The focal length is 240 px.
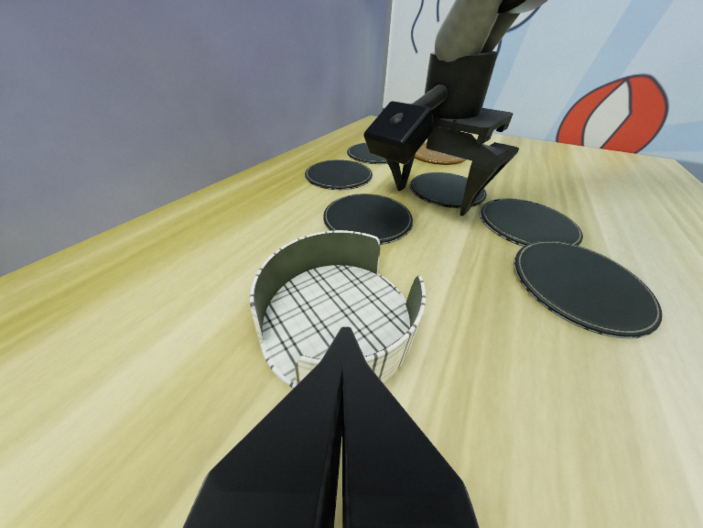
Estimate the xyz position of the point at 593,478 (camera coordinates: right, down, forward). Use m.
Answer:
(0.120, 0.106, 0.120)

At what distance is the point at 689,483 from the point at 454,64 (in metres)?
0.297

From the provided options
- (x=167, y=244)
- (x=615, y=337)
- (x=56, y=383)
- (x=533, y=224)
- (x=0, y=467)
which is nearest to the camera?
(x=0, y=467)

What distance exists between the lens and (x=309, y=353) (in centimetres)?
16.1

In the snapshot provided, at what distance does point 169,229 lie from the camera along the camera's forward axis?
0.262 meters

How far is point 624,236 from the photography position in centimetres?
27.0

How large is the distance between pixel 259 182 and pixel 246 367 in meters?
0.273

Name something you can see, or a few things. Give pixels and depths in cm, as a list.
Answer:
- black coaster (584, 300): 19.6 cm

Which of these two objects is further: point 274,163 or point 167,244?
point 274,163

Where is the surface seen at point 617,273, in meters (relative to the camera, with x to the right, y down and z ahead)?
(0.239, 0.009, 0.217)

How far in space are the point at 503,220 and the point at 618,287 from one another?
0.377ft

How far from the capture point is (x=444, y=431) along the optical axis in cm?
13.3

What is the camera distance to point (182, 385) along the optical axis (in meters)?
0.148

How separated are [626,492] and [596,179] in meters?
0.440

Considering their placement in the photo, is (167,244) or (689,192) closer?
(167,244)

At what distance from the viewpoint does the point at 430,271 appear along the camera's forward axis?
0.733 ft

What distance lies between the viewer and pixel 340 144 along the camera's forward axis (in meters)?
0.478

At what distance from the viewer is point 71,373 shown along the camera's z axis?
0.496ft
